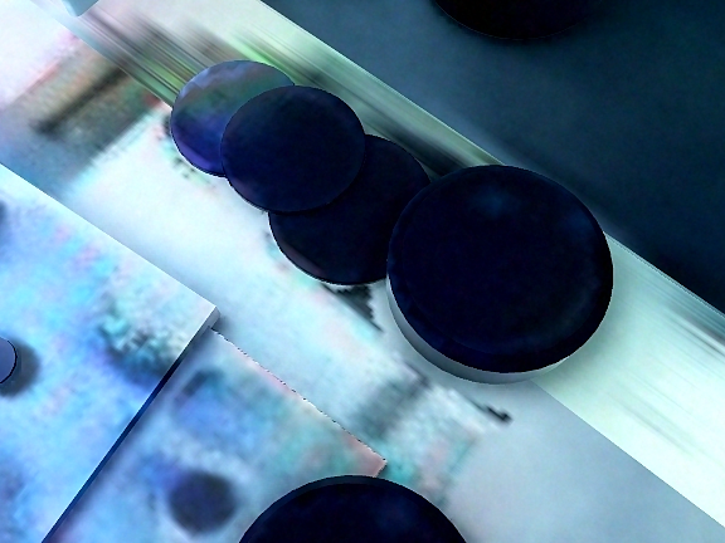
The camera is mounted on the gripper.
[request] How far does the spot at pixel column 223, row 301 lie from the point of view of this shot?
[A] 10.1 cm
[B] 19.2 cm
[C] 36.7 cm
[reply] [B] 19.2 cm
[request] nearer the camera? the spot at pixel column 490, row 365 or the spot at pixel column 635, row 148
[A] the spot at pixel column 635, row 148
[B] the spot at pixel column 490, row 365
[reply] [B] the spot at pixel column 490, row 365
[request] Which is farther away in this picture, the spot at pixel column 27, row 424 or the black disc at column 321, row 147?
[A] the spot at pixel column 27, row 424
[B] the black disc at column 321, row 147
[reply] [B] the black disc at column 321, row 147
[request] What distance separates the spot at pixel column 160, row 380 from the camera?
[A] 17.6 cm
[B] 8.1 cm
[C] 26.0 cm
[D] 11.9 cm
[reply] [A] 17.6 cm
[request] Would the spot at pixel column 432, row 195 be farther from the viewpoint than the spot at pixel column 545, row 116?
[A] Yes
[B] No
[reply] [B] No
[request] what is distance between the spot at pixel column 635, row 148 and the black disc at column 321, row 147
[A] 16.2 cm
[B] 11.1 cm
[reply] [B] 11.1 cm
